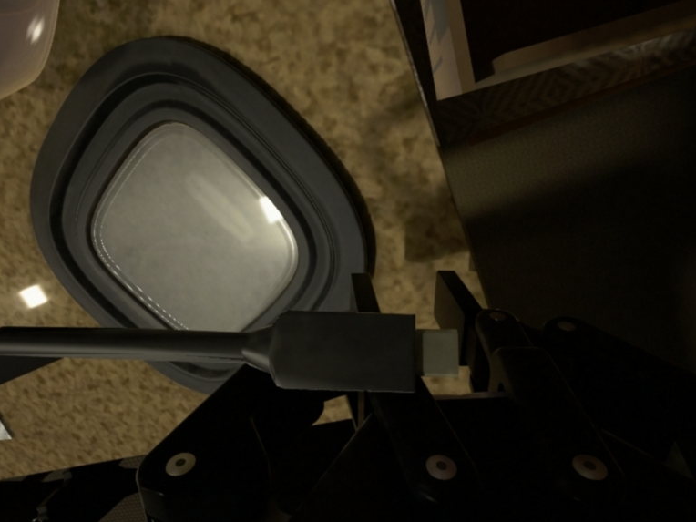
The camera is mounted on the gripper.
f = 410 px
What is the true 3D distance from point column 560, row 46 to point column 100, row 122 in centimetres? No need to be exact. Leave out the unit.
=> 21
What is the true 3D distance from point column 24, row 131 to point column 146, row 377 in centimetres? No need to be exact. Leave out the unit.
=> 16
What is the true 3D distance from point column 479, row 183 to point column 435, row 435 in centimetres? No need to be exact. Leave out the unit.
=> 99
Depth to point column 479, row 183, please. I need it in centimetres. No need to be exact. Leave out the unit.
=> 99
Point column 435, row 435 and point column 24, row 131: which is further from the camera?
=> point column 24, row 131
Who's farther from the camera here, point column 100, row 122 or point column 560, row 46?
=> point column 100, row 122
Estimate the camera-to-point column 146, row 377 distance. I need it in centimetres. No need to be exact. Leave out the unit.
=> 27
